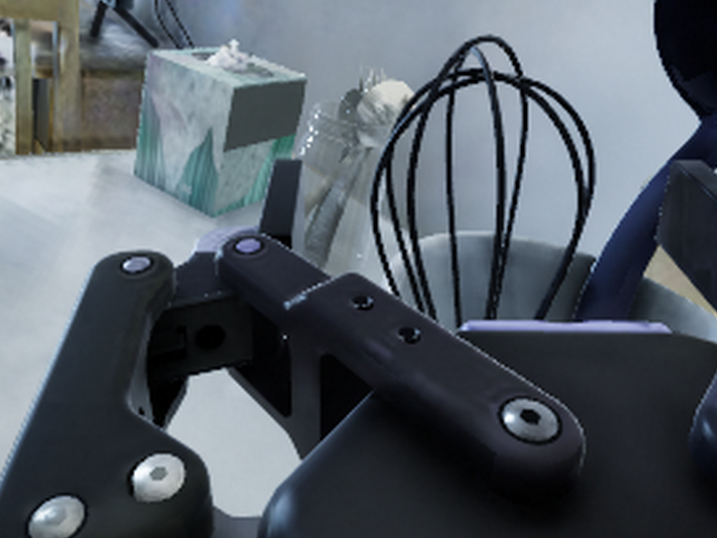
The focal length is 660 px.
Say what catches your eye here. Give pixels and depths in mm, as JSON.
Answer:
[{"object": "black wire whisk", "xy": [471, 74], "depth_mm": 167}]

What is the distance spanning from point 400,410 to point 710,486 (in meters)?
0.03

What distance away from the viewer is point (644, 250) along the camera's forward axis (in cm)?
23.4

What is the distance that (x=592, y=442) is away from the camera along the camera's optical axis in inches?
3.32

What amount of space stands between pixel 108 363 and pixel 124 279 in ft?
0.07

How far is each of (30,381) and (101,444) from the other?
1.139 feet

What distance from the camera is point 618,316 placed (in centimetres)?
23.8

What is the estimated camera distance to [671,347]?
0.10 m

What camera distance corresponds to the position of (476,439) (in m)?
0.08

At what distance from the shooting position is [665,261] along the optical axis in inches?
21.55

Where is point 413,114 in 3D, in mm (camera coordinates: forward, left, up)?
(165, -14, 41)

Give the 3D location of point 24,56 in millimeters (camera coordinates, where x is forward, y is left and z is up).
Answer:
(942, 512, 328)

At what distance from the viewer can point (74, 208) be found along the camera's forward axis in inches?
22.15

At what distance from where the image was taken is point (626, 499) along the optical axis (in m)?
0.08
